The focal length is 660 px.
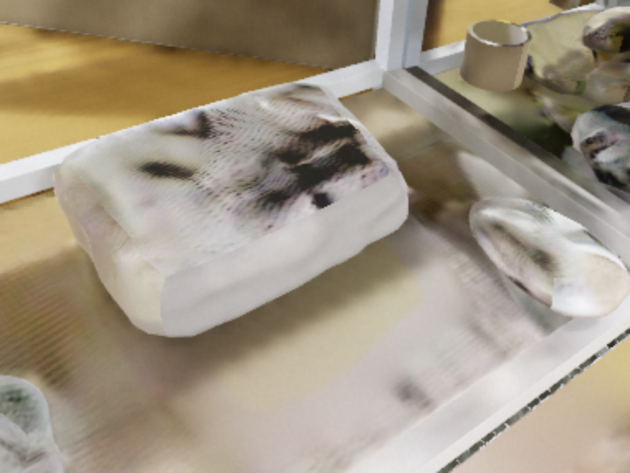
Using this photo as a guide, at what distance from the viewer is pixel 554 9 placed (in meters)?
1.052

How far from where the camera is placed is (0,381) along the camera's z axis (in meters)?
0.493

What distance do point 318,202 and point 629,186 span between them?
12.84 inches

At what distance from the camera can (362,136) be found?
23.90 inches

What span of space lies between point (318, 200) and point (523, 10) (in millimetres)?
696

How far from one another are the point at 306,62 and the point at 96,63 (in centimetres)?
26.4

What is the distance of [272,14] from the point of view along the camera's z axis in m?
0.823

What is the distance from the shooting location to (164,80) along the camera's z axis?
82.6 centimetres

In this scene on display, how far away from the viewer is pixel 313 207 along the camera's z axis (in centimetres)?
53.5

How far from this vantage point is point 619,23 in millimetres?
858

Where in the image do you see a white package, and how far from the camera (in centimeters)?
(319, 181), 55.6 centimeters

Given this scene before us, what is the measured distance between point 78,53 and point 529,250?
2.084ft

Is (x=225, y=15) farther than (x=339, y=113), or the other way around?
(x=225, y=15)

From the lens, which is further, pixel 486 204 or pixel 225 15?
pixel 225 15

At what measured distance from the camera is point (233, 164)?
56.8 cm

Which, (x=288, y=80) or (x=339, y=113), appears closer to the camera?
(x=339, y=113)

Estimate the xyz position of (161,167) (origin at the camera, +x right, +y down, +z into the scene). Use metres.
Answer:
(-0.128, -0.058, 0.567)

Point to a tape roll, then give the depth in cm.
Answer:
(493, 48), 79.3 cm

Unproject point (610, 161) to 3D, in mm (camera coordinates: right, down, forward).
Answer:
(300, -76, 640)
